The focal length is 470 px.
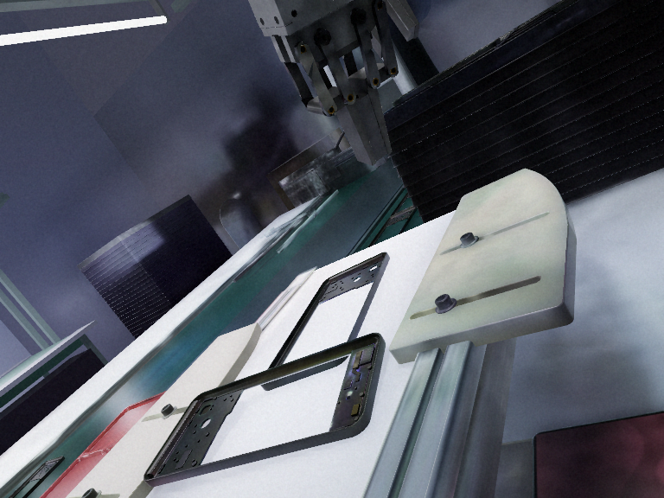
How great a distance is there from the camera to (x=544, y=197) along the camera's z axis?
1.120 feet

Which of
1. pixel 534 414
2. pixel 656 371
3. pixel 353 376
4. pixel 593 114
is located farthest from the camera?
pixel 593 114

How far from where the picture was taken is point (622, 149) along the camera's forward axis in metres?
0.56

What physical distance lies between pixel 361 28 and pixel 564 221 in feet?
0.66

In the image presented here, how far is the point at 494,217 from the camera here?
363 mm

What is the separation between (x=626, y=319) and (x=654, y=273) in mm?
61

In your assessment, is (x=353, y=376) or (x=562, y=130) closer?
(x=353, y=376)

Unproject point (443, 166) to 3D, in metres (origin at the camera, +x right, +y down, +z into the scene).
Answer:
(0.155, -0.114, 0.656)

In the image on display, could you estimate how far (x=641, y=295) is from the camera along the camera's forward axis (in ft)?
1.28

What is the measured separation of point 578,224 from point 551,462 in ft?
1.13

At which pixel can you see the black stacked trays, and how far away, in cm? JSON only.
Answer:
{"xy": [474, 72], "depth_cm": 58.6}

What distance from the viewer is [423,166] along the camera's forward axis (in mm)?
665

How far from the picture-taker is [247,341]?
17.85 inches

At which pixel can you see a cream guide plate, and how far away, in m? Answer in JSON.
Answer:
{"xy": [501, 277], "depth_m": 0.276}

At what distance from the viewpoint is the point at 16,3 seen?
1.42 metres

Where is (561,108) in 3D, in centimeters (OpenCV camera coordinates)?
(27.5, -16.8, 56.8)

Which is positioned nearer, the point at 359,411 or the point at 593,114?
the point at 359,411

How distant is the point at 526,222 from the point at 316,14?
204 mm

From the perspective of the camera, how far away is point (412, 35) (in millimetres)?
489
